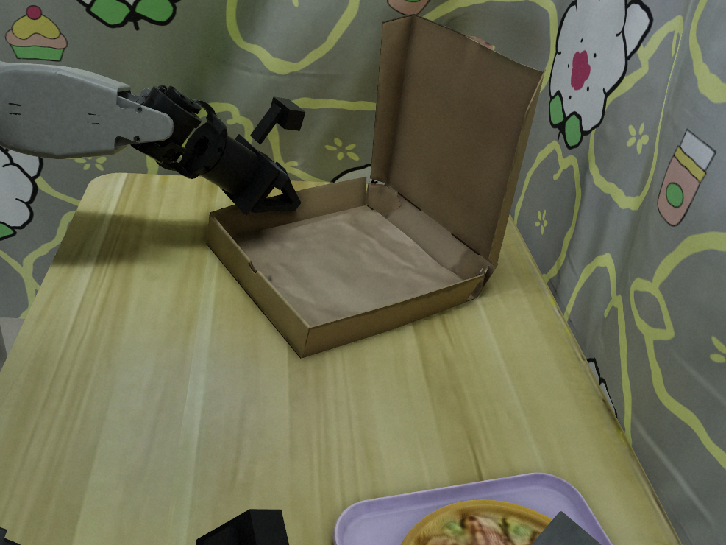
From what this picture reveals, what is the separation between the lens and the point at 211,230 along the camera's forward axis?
0.877 m

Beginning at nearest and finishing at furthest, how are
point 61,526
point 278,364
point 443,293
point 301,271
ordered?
1. point 61,526
2. point 278,364
3. point 443,293
4. point 301,271

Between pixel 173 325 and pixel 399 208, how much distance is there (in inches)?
14.13

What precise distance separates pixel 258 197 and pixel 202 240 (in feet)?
0.369

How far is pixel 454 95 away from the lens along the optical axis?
2.776 feet

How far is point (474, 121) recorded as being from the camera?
828 millimetres

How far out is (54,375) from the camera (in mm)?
683

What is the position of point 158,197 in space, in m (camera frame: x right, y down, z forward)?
(-0.279, -0.102, 0.977)

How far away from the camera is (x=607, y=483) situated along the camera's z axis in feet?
2.111

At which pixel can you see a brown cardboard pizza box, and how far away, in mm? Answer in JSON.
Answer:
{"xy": [475, 145], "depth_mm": 835}

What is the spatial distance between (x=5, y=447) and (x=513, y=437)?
17.76 inches

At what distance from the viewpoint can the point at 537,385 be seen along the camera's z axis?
741 mm

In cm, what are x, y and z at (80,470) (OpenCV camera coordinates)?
(-23.5, 16.4, 59.7)

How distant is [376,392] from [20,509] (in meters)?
0.324

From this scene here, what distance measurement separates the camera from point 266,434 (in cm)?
65.0

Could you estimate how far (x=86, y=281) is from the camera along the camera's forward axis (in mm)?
808

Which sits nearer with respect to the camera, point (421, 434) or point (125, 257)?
point (421, 434)

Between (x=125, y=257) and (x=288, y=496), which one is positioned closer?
(x=288, y=496)
